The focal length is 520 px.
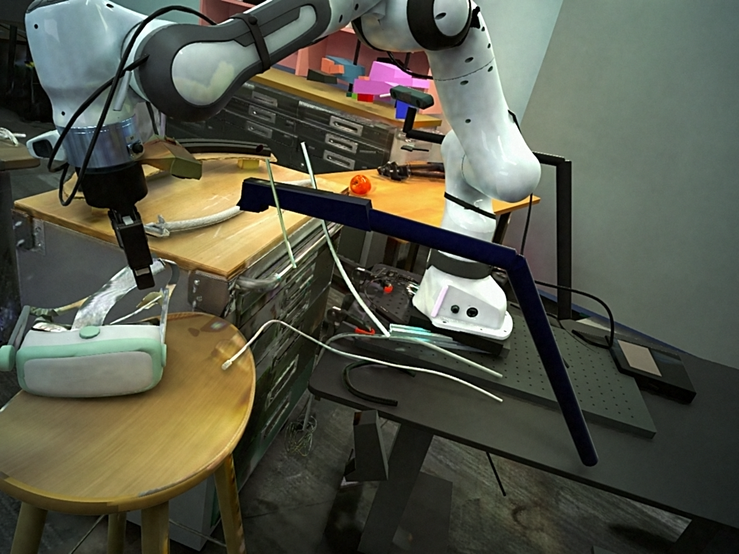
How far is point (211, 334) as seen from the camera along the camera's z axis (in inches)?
35.12

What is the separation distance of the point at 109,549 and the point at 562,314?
1223mm

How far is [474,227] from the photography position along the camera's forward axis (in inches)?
39.96

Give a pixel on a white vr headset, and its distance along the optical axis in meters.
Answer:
[63,363], 0.684 meters

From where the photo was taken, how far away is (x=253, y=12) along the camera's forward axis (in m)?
0.578

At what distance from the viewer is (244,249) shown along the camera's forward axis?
1001 millimetres

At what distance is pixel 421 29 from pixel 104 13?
40.5 centimetres

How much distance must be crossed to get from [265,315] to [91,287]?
0.343m

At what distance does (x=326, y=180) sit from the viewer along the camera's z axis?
5.020ft

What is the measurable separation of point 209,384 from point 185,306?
0.681 ft

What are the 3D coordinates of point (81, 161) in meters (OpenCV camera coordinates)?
(-0.333, -0.134, 0.597)

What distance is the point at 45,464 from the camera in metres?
0.601

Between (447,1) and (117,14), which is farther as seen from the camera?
(447,1)

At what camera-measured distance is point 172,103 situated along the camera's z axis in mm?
548

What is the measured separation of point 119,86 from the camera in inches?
23.19

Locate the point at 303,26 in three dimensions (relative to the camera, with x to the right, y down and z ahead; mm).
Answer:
(-80, -302, 623)

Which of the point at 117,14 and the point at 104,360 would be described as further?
the point at 104,360

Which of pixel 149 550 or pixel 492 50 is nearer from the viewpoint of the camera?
pixel 149 550
